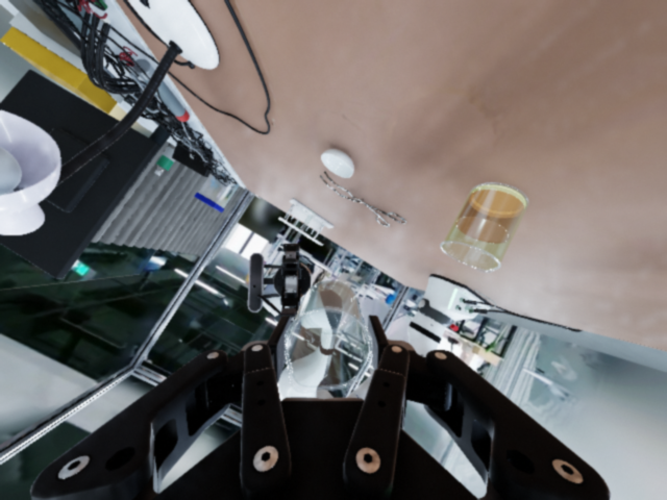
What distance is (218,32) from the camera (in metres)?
0.311

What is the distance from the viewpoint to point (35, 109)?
86.1 centimetres

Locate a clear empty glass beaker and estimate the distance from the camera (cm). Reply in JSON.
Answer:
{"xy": [336, 332], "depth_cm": 20.1}

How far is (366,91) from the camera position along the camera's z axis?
0.879 ft

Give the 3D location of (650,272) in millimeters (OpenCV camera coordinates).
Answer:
(399, 28, 287)

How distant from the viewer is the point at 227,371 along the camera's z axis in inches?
3.99

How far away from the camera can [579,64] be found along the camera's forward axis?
0.508 feet

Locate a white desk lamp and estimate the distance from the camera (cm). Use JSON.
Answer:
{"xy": [22, 146], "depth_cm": 25.1}

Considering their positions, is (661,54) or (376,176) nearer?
(661,54)

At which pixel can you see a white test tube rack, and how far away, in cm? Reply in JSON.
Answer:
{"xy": [301, 211], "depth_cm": 98.4}

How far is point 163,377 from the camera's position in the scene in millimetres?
1283

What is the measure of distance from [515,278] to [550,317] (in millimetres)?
231

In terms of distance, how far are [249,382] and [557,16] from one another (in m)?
0.263

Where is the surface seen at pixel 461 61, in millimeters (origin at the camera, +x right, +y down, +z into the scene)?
(107, -157, 190)

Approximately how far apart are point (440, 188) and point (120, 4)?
60.0 cm

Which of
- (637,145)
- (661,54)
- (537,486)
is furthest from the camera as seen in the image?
(637,145)

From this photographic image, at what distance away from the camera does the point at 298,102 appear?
35.5 cm

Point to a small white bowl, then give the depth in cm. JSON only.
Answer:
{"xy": [340, 167], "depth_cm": 45.7}

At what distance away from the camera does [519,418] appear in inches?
2.78

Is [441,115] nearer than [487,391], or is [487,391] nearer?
[487,391]

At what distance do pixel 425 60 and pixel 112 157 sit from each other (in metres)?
1.120
